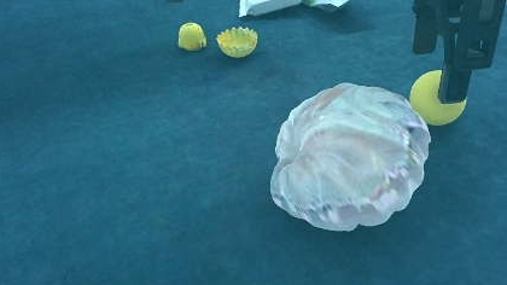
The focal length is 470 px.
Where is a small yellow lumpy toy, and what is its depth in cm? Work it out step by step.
Location: (191, 34)
Opposite edges: (192, 23), (192, 50)
Size in pixels = 50 - 23 = 27 px
Physical size: about 3.2 cm
Depth = focal length * physical size / size in pixels = 470 * 3.2 / 27 = 55.7 cm
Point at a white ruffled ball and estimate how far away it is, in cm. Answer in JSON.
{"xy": [342, 146], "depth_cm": 29.4}
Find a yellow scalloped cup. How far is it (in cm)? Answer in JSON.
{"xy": [240, 42], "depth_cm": 57.4}
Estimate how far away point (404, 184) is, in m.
0.304
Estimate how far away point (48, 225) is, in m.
0.368
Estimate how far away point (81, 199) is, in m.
0.388
